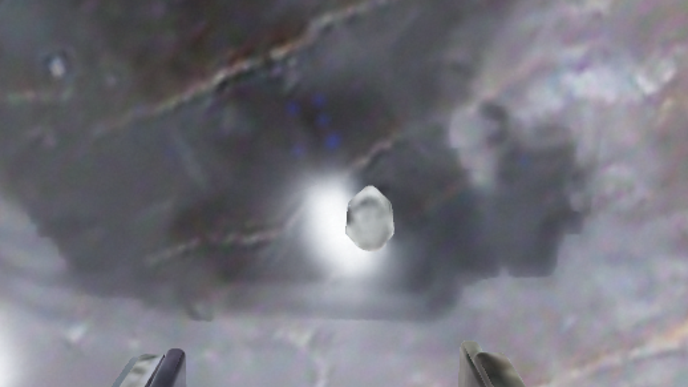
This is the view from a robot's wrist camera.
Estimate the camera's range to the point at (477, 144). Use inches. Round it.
7
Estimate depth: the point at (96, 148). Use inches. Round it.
7
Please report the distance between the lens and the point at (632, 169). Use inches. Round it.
7
